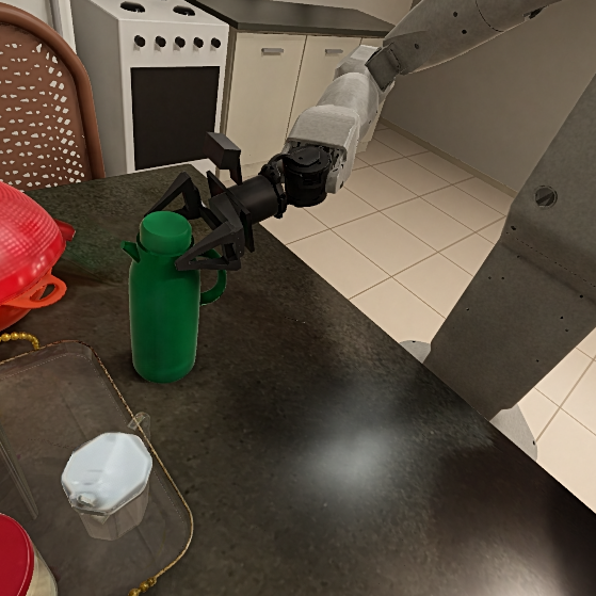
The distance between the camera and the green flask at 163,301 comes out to 519 millimetres.
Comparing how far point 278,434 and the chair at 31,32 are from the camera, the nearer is point 278,434.
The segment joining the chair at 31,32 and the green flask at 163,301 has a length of 700 millimetres.
